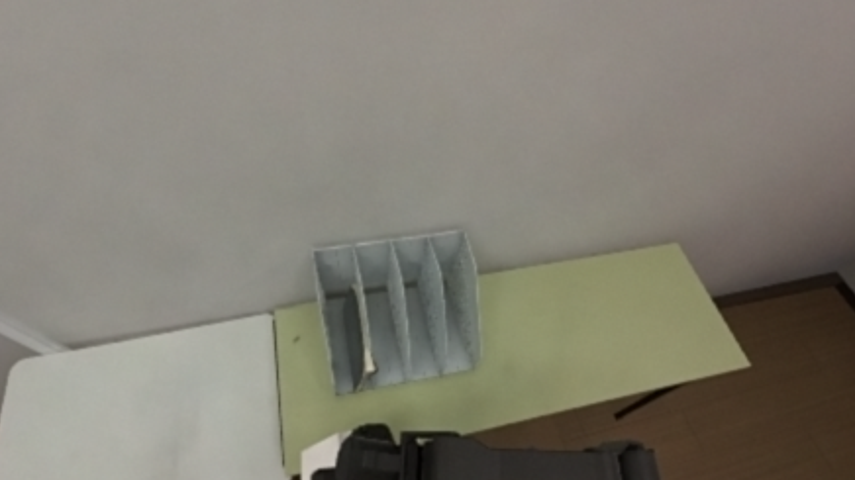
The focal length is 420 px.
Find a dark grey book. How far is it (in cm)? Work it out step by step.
Position in the image: (361, 339)
Edge pixels: (351, 286), (365, 381)
Size in pixels = √((365 − 351)² + (381 − 286)²) = 96 px
Actual size ≈ 21.8 cm
Distance from the camera = focal length × actual size / size in pixels = 420 × 21.8 / 96 = 95.4 cm
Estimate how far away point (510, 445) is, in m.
1.65
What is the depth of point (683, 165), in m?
0.98
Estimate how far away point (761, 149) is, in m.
1.00
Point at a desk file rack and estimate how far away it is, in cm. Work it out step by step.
Position in the image: (428, 337)
Edge pixels: (322, 322), (478, 302)
Size in pixels = √((478 − 322)² + (322 − 302)²) = 157 px
Actual size ≈ 36.9 cm
Distance from the camera = focal length × actual size / size in pixels = 420 × 36.9 / 157 = 98.7 cm
